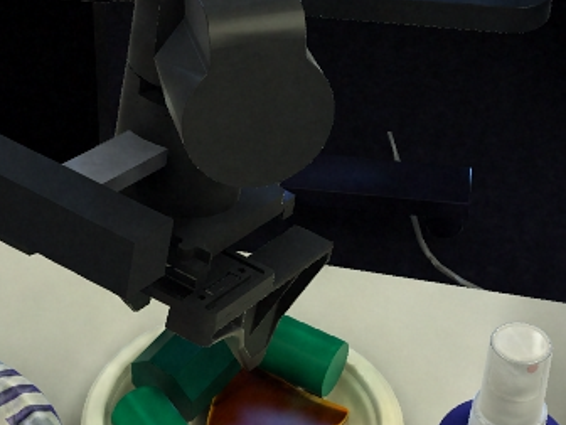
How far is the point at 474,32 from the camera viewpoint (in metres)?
2.46

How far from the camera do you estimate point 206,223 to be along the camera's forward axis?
692 millimetres

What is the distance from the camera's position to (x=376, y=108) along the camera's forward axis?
2.31m

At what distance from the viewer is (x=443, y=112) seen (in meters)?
2.31

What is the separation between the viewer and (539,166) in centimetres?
222.0

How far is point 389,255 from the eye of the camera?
2.07 m

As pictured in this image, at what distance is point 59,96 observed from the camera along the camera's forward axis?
3.327 feet

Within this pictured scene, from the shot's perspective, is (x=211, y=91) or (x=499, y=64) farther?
(x=499, y=64)

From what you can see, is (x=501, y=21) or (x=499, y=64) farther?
(x=499, y=64)

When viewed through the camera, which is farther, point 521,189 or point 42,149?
point 521,189

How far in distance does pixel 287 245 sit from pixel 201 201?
60 millimetres

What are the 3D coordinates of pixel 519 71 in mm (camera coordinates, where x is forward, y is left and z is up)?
(2390, -337, 200)

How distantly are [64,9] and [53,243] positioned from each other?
370 mm

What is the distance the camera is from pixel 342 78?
2.36m

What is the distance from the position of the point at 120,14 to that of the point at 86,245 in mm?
1882

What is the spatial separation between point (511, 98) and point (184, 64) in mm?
1771

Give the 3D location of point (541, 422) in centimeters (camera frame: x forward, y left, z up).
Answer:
(60.6, -9.3, -7.6)

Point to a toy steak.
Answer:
(250, 414)
